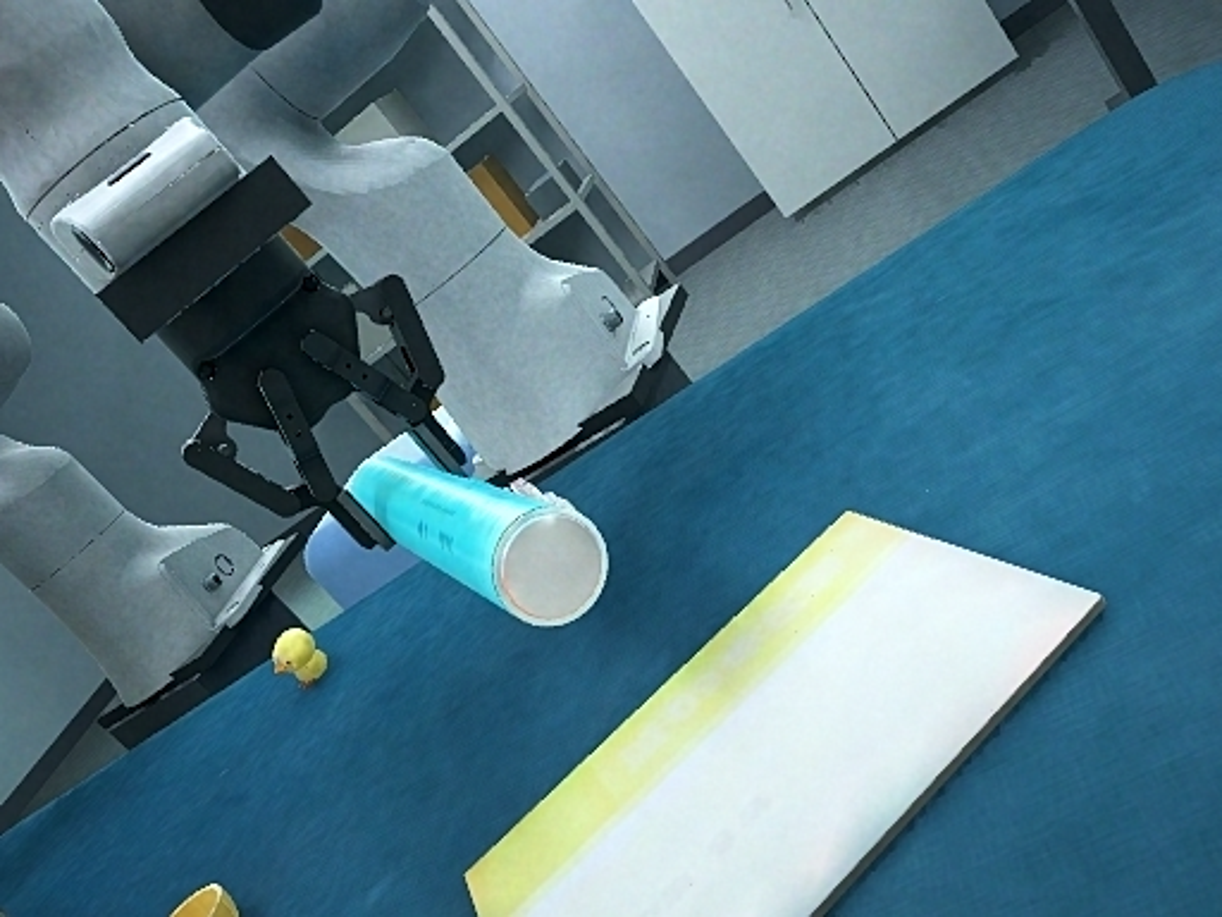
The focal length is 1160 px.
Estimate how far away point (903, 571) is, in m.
0.414
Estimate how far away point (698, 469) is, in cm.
63.9
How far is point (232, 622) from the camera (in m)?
1.078
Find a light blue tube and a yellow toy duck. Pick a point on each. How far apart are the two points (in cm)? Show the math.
Light blue tube: pixel (466, 531), depth ≈ 43.1 cm
Yellow toy duck: pixel (292, 657), depth ≈ 77.4 cm
Difference across the image ≈ 19.1 cm
Depth difference = 77.4 − 43.1 = 34.3 cm
Distance = √(difference across the image² + depth difference²) = √(19.1² + 34.3²) = 39.3 cm
